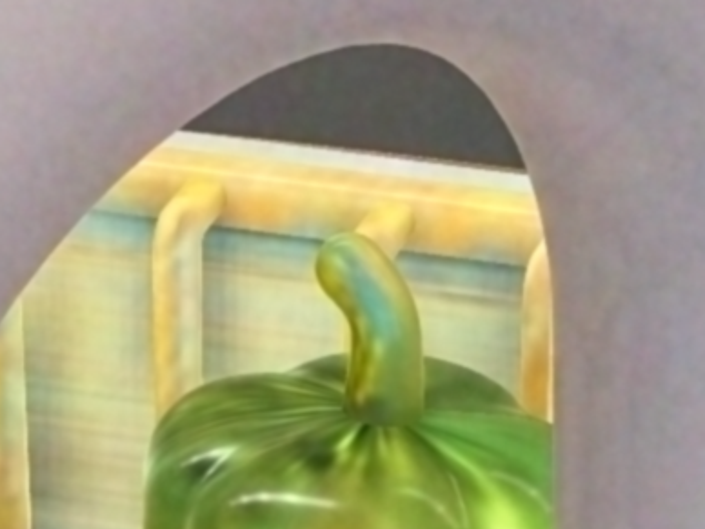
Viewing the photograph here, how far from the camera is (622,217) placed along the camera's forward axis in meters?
0.225

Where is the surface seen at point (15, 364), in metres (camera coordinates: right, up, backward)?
(-0.043, -0.013, -0.568)

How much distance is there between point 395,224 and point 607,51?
13.22 inches

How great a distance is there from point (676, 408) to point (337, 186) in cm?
32.6

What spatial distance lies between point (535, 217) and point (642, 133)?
12.96 inches

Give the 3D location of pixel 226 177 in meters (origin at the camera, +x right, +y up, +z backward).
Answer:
(-0.016, 0.011, -0.561)

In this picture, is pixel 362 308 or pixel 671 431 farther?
pixel 362 308

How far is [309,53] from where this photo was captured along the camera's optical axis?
0.655 ft

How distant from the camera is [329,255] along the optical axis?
1.504 feet

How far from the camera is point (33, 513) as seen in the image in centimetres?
59.1

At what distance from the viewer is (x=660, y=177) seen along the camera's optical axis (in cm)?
22.2

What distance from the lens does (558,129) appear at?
0.221 meters

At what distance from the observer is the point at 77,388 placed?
58.2 cm

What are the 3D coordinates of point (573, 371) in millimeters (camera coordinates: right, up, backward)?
(12, -6, -236)

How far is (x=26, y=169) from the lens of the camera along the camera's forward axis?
0.184 metres

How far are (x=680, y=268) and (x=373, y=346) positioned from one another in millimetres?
232

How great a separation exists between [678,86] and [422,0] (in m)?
0.020

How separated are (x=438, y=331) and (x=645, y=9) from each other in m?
0.351

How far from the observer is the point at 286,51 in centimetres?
19.6

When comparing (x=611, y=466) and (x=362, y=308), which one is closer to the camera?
(x=611, y=466)
